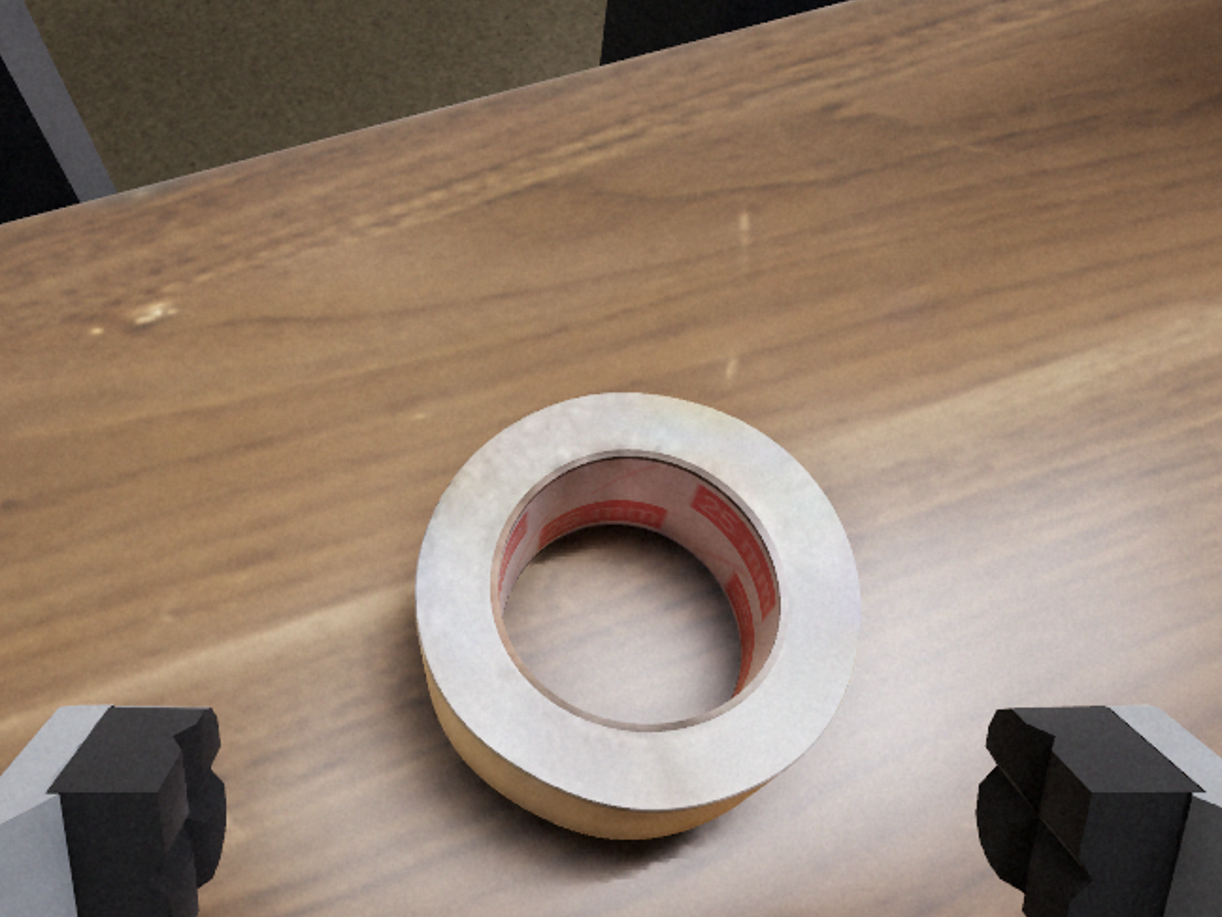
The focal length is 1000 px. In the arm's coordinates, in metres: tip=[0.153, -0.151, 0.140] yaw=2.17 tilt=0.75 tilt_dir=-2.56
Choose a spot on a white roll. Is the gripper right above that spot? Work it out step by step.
White roll: at (804, 591)
Spot straight below the gripper: (564, 830)
Gap right in the image ≈ 0.034 m
Gap up in the image ≈ 0.031 m
Image right, in the arm's axes = (cos(yaw), sin(yaw)) = (cos(2.17), sin(2.17)) = (-0.564, 0.826)
Image up, in the arm's axes = (-sin(yaw), cos(yaw)) = (-0.826, -0.564)
Move = gap right × image right + gap up × image up = 0.034 × (-0.564, 0.826) + 0.031 × (-0.826, -0.564) = (-0.045, 0.011) m
Goal = tip + move = (0.153, -0.151) + (-0.045, 0.011) = (0.108, -0.140) m
Distance to move = √((-0.045)² + 0.011²) = 0.046 m
Lined up (within 0.02 m)? 0.046 ≥ 0.02, so no
